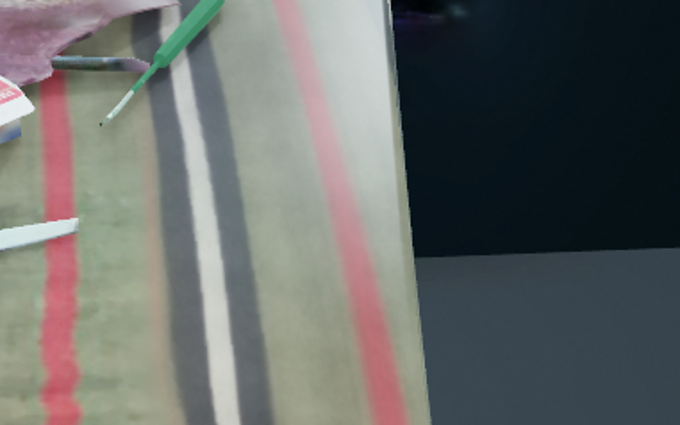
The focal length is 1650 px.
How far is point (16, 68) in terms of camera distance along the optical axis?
871 millimetres

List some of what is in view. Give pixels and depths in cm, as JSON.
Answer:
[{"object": "pinkish purple rag", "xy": [31, 11], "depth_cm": 89.5}, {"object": "thin screwdriver", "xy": [202, 18], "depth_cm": 92.1}]

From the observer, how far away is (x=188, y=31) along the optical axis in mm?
908

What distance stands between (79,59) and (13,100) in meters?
0.080

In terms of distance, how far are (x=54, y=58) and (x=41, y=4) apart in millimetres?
43

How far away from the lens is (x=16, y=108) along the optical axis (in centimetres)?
79.9

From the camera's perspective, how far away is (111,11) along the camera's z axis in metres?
0.912

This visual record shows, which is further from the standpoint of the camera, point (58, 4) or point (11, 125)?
point (58, 4)

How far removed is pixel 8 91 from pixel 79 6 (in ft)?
0.365

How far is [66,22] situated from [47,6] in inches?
0.68

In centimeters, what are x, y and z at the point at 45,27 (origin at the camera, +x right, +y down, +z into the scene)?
(-15.8, -9.9, 88.6)

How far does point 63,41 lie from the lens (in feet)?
2.889

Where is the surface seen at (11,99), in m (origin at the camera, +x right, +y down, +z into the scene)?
(-0.161, -0.055, 0.806)

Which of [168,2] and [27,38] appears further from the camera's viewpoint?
[168,2]

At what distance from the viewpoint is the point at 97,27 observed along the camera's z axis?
89.8 centimetres

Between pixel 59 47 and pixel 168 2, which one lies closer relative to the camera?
pixel 59 47

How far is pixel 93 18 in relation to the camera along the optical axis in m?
0.903

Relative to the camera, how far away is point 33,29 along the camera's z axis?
0.884m
